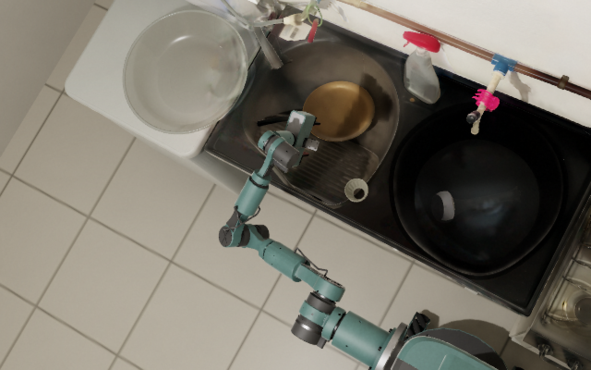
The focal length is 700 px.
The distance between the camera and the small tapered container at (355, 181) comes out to 206 cm.
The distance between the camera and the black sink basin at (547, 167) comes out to 205 cm.
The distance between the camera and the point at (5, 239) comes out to 326 cm.
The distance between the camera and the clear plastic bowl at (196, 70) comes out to 231 cm.
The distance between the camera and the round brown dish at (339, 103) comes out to 237 cm.
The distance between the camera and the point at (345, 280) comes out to 290 cm.
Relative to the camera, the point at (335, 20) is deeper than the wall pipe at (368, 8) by 29 cm.
